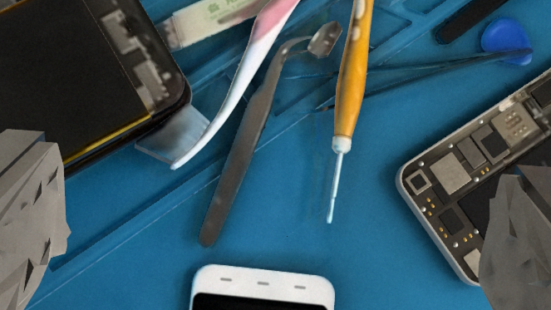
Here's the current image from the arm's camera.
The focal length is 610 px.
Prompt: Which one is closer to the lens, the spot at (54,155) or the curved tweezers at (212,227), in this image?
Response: The spot at (54,155), it seems.

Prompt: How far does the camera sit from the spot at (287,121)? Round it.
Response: About 0.26 m.

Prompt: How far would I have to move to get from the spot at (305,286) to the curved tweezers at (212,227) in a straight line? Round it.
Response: Looks like 0.04 m.

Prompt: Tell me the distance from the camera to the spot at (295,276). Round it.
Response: 0.24 m.

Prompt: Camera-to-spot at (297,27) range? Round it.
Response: 0.27 m or so.

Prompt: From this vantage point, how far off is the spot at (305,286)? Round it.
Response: Maybe 0.24 m.

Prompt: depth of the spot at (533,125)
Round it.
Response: About 0.26 m.

